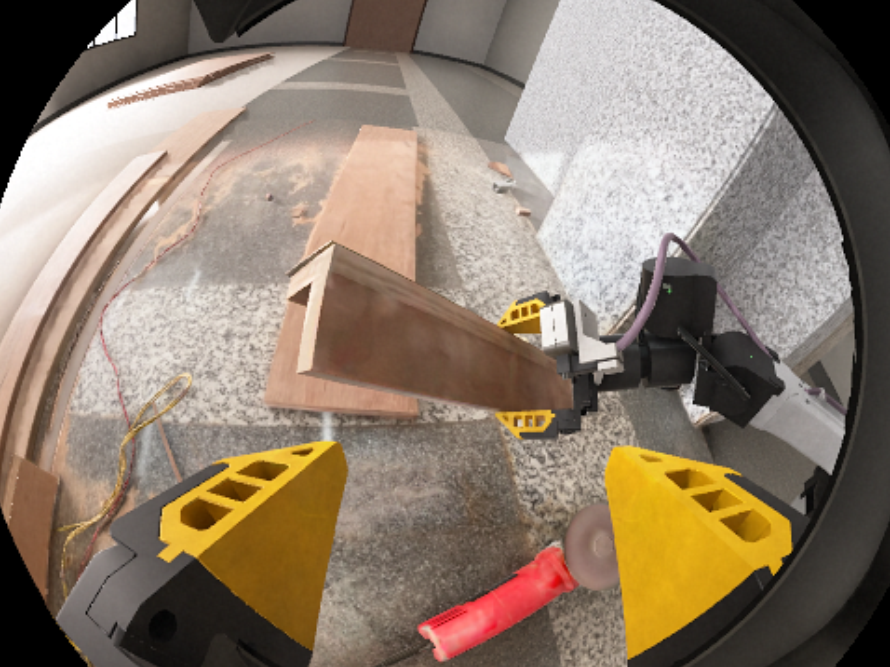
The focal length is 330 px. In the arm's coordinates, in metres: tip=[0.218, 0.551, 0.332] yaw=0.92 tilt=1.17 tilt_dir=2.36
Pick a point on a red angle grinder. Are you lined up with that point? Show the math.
Red angle grinder: at (589, 535)
Going straight down, the gripper lands at: (386, 547)
Gap right in the image ~ 0.261 m
Gap up in the image ~ 0.015 m
Image right, in the arm's axes = (cos(yaw), sin(yaw)) = (cos(0.92), sin(0.92)) = (0.606, 0.796)
Image up, in the arm's axes = (-sin(yaw), cos(yaw)) = (-0.796, 0.606)
Move = gap right * image right + gap up * image up = 0.261 * (0.606, 0.796) + 0.015 * (-0.796, 0.606) = (0.146, 0.217) m
Goal = tip + move = (0.218, 0.551) + (0.146, 0.217) = (0.364, 0.768) m
Distance to move = sqrt(0.146**2 + 0.217**2) = 0.262 m
Lined up (within 0.02 m)? 0.262 >= 0.02, so no
